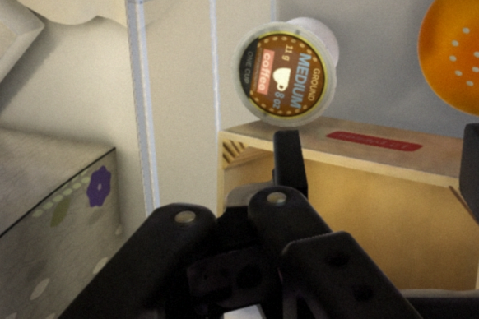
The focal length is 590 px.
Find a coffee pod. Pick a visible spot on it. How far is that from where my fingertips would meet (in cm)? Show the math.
Where the fingertips would meet: at (378, 151), depth ≈ 16.9 cm
Coffee pod: at (292, 58), depth ≈ 27.1 cm
Ahead = object depth - fingertip depth = 27.1 - 16.9 = 10.2 cm
Right of the fingertips ≈ -1.9 cm
Down from the fingertips ≈ -4.1 cm
Total distance = √(ahead² + right² + down²) = √(10.2² + (-1.9)² + (-4.1)²) = 11.2 cm
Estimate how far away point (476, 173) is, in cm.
15.5
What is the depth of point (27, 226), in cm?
31.2
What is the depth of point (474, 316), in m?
0.09
